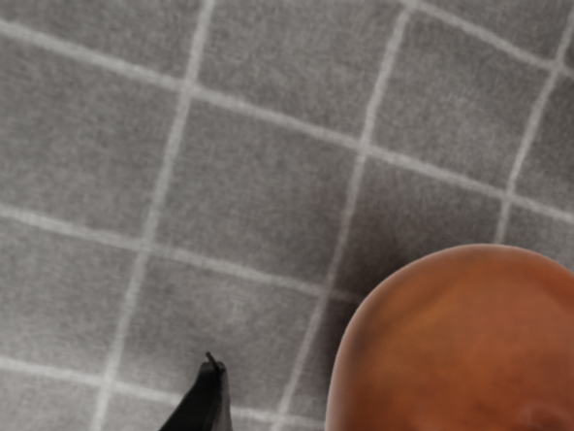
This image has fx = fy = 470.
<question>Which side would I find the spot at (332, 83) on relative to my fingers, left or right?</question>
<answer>left</answer>
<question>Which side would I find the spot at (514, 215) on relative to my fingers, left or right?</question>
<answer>right</answer>
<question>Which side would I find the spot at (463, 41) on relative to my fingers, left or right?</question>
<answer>right</answer>
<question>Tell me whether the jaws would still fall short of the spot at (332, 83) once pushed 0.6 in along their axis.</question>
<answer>Yes.</answer>
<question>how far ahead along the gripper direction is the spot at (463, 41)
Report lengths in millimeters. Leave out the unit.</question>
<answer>34</answer>
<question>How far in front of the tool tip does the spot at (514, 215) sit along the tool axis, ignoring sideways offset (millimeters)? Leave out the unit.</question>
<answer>31</answer>
